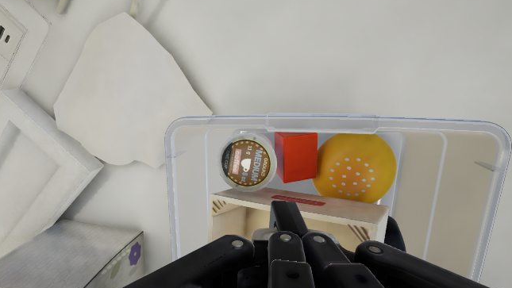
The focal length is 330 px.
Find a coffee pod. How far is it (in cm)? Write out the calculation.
Position in the image: (242, 159)
Edge pixels: (216, 162), (277, 162)
Span in pixels = 277 − 216 = 61 px
Real span ≈ 5.1 cm
Distance from the camera = focal length × real span ÷ span in pixels = 330 × 5.1 ÷ 61 = 27.6 cm
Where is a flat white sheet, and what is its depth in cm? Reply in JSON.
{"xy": [128, 67], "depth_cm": 29.8}
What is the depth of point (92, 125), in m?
0.34
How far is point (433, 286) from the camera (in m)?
0.10
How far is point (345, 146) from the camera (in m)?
0.28
